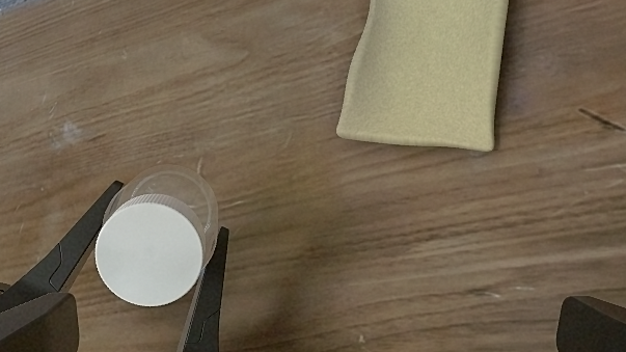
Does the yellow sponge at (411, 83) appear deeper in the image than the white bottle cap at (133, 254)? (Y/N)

Y

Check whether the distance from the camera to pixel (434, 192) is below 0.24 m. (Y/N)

N

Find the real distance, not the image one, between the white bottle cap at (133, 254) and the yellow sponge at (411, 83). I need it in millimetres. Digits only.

184

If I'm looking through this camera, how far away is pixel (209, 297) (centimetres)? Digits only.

25.1

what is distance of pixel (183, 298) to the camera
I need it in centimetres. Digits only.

35.0

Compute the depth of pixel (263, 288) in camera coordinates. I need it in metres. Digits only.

0.336

